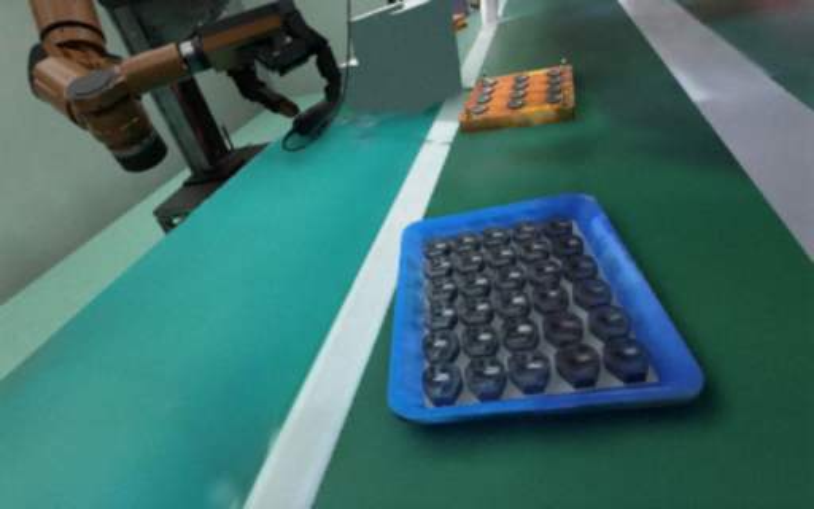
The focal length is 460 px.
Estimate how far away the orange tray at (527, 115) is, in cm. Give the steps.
True size ≈ 14.9 cm
Opposite edges: (467, 101), (573, 88)
Size in pixels = sqrt((573 - 467)^2 + (101 - 88)^2) = 107 px
Depth = focal length * true size / size in pixels = 460 * 14.9 / 107 = 64.1 cm
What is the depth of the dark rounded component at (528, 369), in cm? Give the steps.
True size ≈ 2.9 cm
Opposite edges: (526, 348), (532, 394)
Size in pixels = sqrt((532 - 526)^2 + (394 - 348)^2) = 46 px
Depth = focal length * true size / size in pixels = 460 * 2.9 / 46 = 29.0 cm
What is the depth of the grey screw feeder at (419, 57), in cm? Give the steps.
True size ≈ 17.7 cm
Opposite edges: (354, 57), (459, 57)
Size in pixels = 459 - 354 = 105 px
Depth = focal length * true size / size in pixels = 460 * 17.7 / 105 = 77.5 cm
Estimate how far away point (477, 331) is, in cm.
30.9
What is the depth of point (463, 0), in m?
1.42
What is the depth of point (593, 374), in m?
0.26
